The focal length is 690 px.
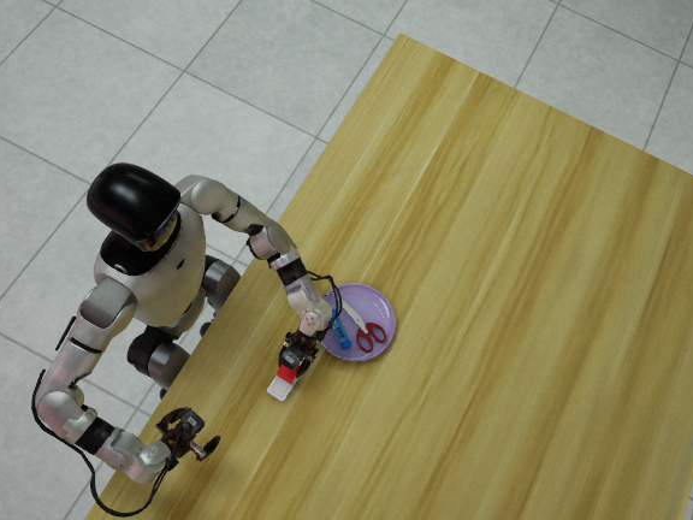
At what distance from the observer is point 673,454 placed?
1610 millimetres

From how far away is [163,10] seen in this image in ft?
9.502

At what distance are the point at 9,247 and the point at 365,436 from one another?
155.5 cm

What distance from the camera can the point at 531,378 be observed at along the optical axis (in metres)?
1.657

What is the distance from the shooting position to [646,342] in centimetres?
171.6

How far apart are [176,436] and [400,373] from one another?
54.9 cm

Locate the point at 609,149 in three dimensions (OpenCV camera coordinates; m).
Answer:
(0.754, -0.316, 1.937)

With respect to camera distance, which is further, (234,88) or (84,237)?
(234,88)

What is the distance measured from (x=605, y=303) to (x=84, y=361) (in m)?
1.245

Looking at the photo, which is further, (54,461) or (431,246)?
(54,461)

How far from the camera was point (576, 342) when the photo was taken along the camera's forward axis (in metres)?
1.702

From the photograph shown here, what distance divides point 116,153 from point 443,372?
160.9 cm

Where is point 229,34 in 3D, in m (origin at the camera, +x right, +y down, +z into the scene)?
(-0.484, -0.934, 2.877)

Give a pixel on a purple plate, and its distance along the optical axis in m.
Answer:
[362, 297], 1.700 m

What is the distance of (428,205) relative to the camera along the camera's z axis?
71.67 inches

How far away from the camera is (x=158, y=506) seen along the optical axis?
1.487m

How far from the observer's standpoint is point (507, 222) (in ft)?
5.969

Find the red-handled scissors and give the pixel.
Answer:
(368,325)

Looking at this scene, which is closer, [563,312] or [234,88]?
[563,312]
